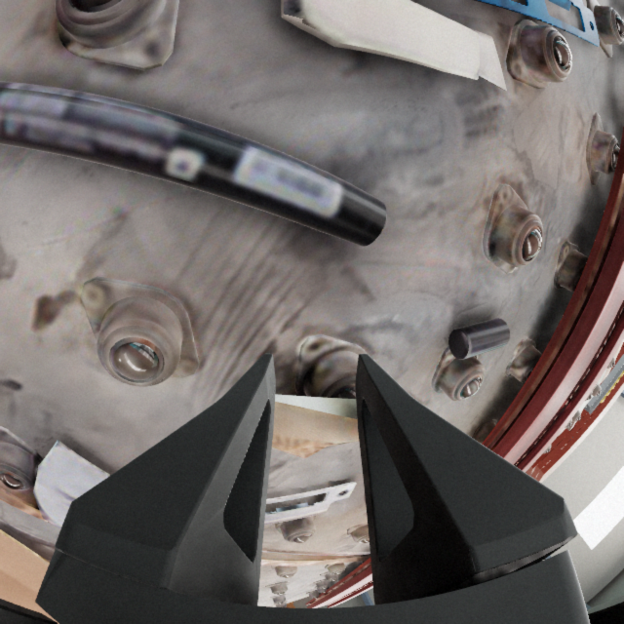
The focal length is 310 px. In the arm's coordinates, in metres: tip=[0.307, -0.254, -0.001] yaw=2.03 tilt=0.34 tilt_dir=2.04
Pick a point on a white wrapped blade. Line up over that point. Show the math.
White wrapped blade: pixel (451, 39)
Going straight down, the gripper lands at: (306, 350)
Offset right in the image ≈ 0.046 m
Offset up in the image ≈ 0.108 m
Image right, in the arm's axes = (cos(yaw), sin(yaw)) = (cos(2.03), sin(2.03)) = (-0.443, 0.896)
Image up, in the arm's axes = (-sin(yaw), cos(yaw)) = (-0.896, -0.443)
Move = offset right * image right + offset up * image up = 0.046 * (-0.443, 0.896) + 0.108 * (-0.896, -0.443) = (-0.117, -0.007) m
New position = tip + move = (0.307, -0.254) + (-0.117, -0.007) = (0.190, -0.261) m
Distance to move = sqrt((-0.117)^2 + (-0.007)^2) = 0.117 m
Lined up before moving (within 0.02 m)? 0.117 >= 0.02, so no
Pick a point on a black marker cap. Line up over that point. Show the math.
Black marker cap: pixel (476, 339)
Going straight down, the gripper lands at: (306, 350)
Offset right in the image ≈ 0.076 m
Offset up in the image ≈ -0.007 m (measured in the arm's xy plane; from this camera angle, the point appears above the landing spot)
Image right, in the arm's axes = (cos(yaw), sin(yaw)) = (cos(2.03), sin(2.03)) = (-0.443, 0.896)
Image up, in the arm's axes = (-sin(yaw), cos(yaw)) = (-0.896, -0.443)
Move = offset right * image right + offset up * image up = 0.076 * (-0.443, 0.896) + (-0.007) * (-0.896, -0.443) = (-0.027, 0.071) m
New position = tip + move = (0.307, -0.254) + (-0.027, 0.071) = (0.280, -0.183) m
Distance to move = sqrt((-0.027)^2 + 0.071^2) = 0.076 m
Lined up before moving (within 0.02 m)? 0.076 >= 0.02, so no
